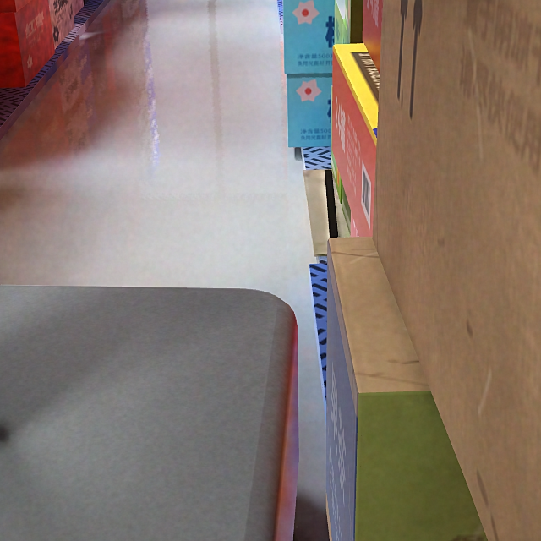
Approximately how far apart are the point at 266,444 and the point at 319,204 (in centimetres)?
105.3

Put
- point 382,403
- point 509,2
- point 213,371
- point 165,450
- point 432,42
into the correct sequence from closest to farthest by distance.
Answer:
1. point 509,2
2. point 432,42
3. point 382,403
4. point 165,450
5. point 213,371

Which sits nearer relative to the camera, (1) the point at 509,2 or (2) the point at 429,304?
(1) the point at 509,2

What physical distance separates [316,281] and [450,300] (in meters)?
1.096

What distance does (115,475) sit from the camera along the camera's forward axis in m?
0.674

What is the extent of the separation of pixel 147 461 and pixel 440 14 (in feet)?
1.479

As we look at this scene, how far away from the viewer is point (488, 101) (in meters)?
0.289

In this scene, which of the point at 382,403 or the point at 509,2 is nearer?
the point at 509,2

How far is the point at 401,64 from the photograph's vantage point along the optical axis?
0.431 meters

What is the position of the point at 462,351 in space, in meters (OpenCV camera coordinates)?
(0.073, 0.031, 0.336)

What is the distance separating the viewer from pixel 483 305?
304 mm

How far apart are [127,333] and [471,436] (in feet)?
1.885

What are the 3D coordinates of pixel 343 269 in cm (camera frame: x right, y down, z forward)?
(4.2, -0.1, 51.0)

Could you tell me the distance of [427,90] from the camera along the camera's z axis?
1.238ft

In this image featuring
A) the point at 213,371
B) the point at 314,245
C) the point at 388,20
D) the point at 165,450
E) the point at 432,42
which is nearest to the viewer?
the point at 432,42

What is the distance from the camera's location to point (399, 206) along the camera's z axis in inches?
17.69

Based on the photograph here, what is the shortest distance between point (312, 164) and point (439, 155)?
1595 mm

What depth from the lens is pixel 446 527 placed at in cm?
43.7

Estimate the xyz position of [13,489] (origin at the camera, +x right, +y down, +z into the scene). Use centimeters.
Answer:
(-19.3, 16.4, 66.2)

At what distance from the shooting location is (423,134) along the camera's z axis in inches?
15.24

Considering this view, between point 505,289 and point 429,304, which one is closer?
point 505,289

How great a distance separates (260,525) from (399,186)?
0.295 m

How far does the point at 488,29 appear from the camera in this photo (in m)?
0.287
